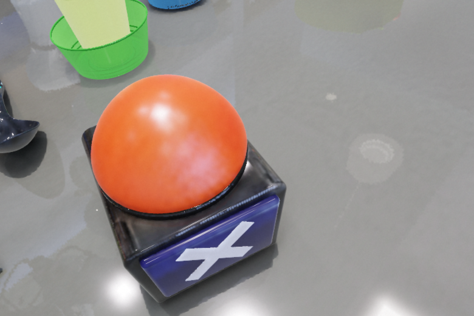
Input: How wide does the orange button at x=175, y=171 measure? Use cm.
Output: Around 8.7 cm
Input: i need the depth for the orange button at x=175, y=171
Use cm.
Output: Around 13.7 cm
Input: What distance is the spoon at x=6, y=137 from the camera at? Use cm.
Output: Around 31.5 cm
